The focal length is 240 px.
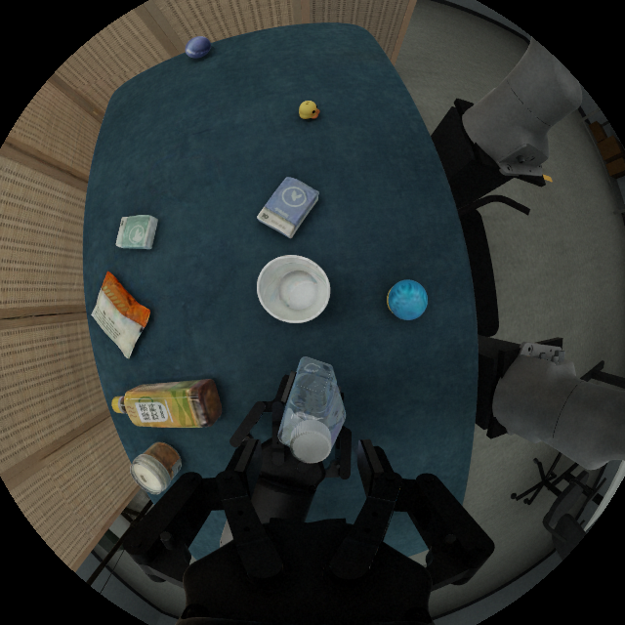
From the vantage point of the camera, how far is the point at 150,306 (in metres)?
0.329

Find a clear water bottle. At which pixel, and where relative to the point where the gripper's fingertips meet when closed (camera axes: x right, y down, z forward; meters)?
(311, 386), offset (0.001, -0.025, 0.072)

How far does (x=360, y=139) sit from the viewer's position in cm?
31.4

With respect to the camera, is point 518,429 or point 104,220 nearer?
point 518,429

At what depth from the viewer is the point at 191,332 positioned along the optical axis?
0.330m

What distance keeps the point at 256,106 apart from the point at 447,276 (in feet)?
1.413

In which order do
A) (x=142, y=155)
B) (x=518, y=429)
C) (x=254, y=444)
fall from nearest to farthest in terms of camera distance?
(x=254, y=444) < (x=518, y=429) < (x=142, y=155)

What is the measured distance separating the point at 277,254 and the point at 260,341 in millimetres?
122

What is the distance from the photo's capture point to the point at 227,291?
327 millimetres

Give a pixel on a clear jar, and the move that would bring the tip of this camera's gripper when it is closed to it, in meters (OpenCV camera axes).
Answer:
(164, 453), offset (-0.248, 0.147, 0.169)

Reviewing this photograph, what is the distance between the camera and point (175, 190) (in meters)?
0.320

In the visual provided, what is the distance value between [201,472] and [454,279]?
1.765 feet

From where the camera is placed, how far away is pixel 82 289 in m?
0.671

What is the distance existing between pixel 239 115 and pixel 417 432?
0.613 meters

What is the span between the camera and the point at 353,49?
11.79 inches

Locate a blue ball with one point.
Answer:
[414, 301]

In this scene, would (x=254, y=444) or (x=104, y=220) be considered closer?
(x=254, y=444)

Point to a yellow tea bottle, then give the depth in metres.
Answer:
(196, 406), 0.274 metres

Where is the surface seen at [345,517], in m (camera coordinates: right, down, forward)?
(0.062, 0.390, 0.346)

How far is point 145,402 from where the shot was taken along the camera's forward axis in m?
0.275

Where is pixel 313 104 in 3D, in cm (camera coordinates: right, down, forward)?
(0.2, -32.8, 28.6)
